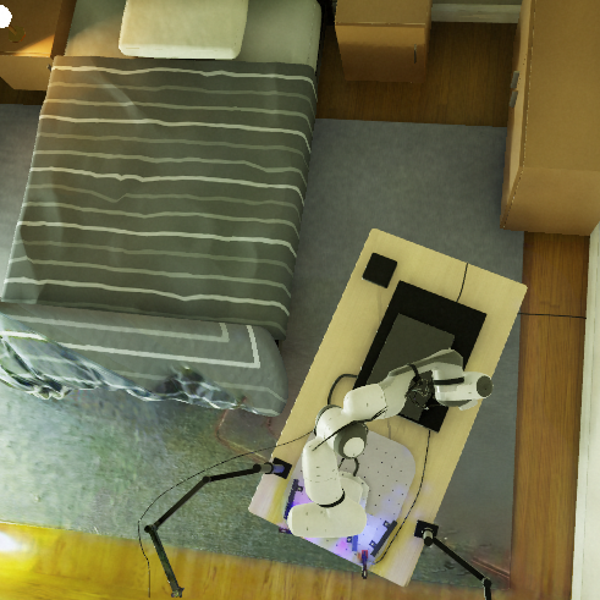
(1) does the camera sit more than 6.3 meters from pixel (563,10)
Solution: No
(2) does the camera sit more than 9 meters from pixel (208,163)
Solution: No
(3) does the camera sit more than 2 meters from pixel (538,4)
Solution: Yes
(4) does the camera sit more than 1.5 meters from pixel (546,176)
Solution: Yes
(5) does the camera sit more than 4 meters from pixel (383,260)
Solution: No
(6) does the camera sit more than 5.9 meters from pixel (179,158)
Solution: No
